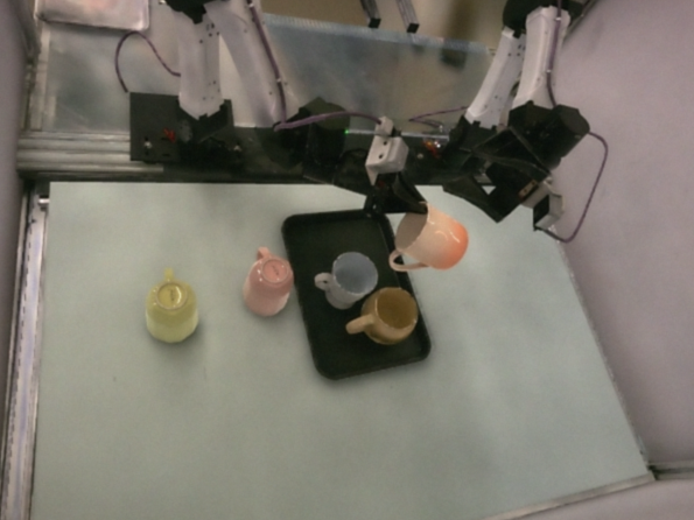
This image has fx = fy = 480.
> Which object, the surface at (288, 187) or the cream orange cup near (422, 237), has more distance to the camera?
It would be the surface at (288, 187).
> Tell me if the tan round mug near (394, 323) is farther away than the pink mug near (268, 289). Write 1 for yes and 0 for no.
1
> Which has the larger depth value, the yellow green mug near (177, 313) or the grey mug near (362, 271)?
That's the grey mug.
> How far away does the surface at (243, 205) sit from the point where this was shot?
That's 981 mm.
